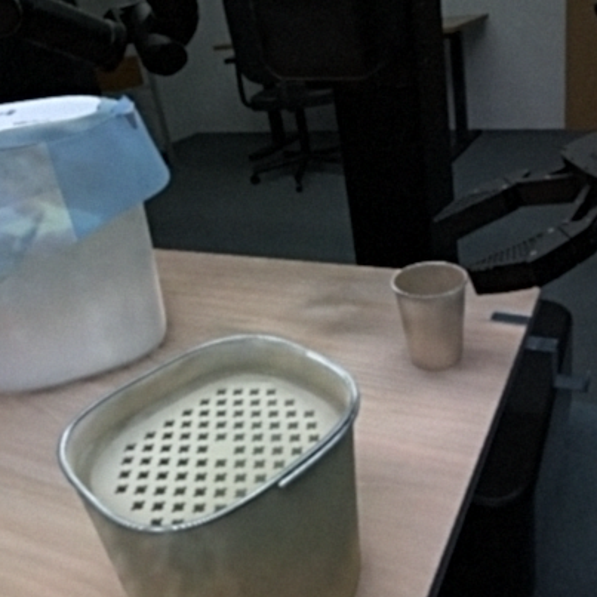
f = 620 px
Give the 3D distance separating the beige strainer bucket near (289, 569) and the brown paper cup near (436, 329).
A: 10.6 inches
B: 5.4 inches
A
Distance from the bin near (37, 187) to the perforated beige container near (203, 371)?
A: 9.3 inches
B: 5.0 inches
A
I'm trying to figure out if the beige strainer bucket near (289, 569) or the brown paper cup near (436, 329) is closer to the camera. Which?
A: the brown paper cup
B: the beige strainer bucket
B
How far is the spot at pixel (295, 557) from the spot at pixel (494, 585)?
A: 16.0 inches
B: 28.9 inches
B
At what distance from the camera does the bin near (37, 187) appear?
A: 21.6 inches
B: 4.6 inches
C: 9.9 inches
A
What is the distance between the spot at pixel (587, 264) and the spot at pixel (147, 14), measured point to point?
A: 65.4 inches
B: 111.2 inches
A
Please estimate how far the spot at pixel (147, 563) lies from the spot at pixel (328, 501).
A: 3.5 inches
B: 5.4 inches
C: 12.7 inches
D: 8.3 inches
A
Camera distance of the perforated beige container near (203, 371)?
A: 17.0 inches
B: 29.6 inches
A
